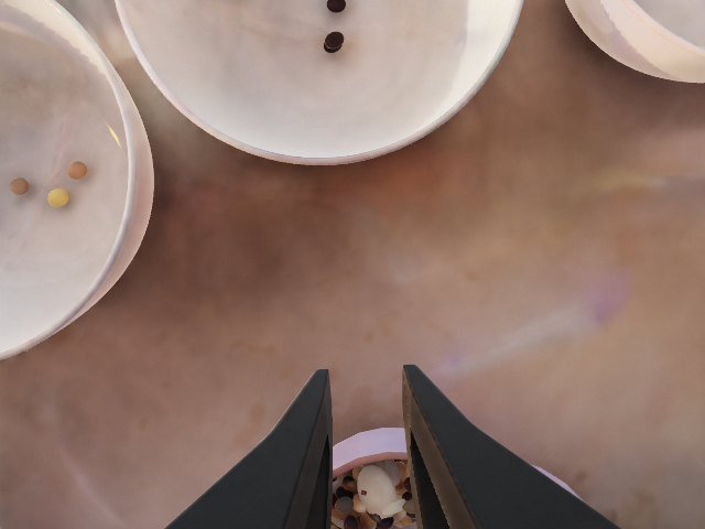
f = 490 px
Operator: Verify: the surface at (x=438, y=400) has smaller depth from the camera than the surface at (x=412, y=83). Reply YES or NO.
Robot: YES
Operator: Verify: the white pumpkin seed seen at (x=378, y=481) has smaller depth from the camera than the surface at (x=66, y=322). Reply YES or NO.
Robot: NO
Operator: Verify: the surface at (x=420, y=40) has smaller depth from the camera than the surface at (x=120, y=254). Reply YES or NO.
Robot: NO
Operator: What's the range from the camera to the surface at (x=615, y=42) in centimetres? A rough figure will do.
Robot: From the look of it, the surface at (x=615, y=42) is 16cm from the camera.
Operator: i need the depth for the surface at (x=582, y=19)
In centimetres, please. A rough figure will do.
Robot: The z-distance from the camera to the surface at (x=582, y=19) is 16cm.
